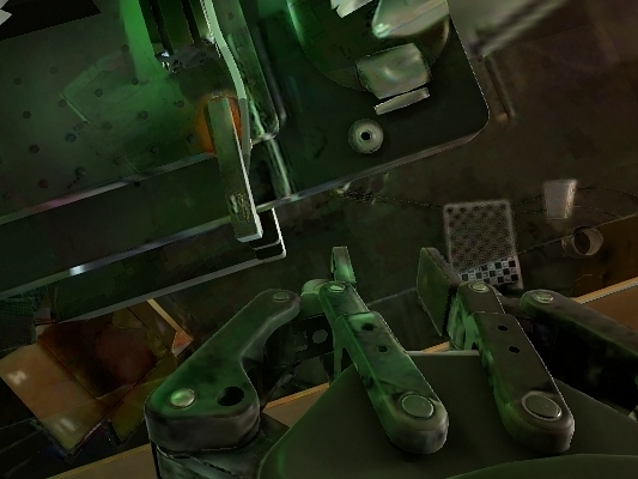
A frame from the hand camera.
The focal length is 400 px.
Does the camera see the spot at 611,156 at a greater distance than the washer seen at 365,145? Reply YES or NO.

YES.

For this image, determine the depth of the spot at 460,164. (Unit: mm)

1209 mm.

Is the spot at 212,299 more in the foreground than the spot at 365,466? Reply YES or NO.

NO.

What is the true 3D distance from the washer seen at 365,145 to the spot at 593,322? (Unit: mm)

192 mm.

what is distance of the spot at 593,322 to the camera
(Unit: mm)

114 mm.

